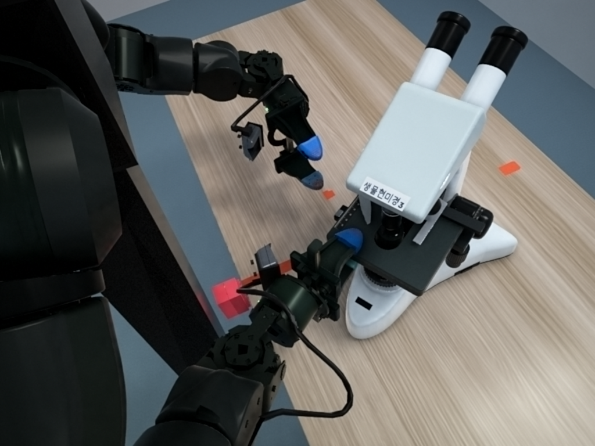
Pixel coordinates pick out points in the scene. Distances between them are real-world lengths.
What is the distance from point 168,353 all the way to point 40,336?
494 mm

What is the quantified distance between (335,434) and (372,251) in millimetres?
252

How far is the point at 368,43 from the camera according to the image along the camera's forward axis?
990mm

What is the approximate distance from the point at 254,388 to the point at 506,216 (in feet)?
1.763

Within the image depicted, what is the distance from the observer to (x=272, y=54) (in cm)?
67.1

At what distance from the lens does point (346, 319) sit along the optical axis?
2.027 feet

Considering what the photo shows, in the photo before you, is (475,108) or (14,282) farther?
(475,108)

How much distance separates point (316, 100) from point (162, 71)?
0.377 meters

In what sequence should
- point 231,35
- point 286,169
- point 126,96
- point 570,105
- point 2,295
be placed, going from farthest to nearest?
point 126,96 → point 570,105 → point 231,35 → point 286,169 → point 2,295

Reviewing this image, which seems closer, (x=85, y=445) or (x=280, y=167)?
(x=85, y=445)

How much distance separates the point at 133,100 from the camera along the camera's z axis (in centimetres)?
213.6

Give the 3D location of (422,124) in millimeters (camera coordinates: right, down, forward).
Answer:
(124, -98, 428)

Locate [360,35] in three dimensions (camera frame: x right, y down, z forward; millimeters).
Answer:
(148, -441, 1010)

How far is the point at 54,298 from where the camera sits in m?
0.202

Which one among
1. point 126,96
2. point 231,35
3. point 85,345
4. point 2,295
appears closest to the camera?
point 2,295

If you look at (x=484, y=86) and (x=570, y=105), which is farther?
(x=570, y=105)

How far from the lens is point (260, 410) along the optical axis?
0.371 meters

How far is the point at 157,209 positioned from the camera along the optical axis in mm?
496

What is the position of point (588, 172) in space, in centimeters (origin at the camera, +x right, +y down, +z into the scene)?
(107.5, -18.8, 158.9)

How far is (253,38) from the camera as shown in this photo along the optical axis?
1054 mm

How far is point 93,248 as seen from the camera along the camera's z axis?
0.214 m

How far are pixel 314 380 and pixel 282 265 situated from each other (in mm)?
188

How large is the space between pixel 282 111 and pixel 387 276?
26.9 centimetres
